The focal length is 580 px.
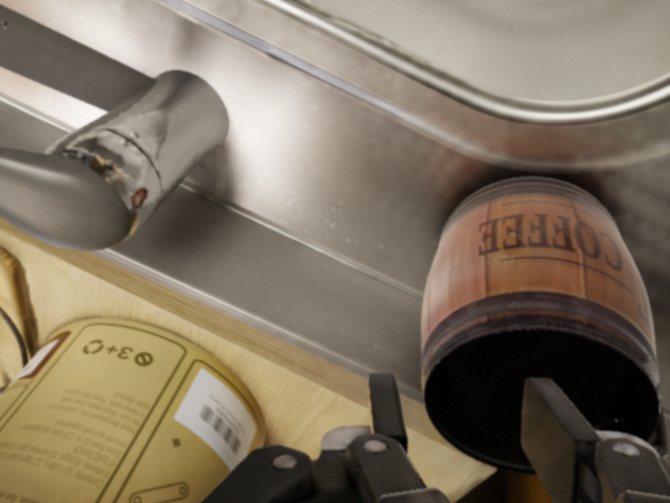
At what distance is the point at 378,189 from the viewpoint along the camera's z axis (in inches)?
11.82

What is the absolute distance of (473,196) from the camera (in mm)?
282

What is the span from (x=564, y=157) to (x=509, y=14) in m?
0.126

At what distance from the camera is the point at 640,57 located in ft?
0.865

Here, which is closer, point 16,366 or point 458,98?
point 458,98

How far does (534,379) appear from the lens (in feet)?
0.520

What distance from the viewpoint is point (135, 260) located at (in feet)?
0.903

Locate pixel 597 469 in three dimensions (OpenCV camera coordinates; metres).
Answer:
(0.053, 0.044, 0.117)

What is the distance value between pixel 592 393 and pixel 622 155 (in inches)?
4.30

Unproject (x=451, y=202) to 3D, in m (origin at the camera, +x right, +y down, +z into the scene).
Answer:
(0.059, -0.025, 0.296)

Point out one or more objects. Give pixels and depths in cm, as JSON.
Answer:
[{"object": "tap lever", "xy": [59, 198], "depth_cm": 20.5}, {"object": "faucet", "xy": [55, 66], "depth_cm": 24.5}]

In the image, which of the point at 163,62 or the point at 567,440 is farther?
the point at 163,62

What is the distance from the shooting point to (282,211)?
1.055 ft

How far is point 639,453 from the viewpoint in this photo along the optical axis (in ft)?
0.387

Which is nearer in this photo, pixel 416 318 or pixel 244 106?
pixel 244 106

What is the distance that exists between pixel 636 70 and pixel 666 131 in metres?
0.031

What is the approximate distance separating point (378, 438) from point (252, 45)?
8.06 inches

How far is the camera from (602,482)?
0.112 metres
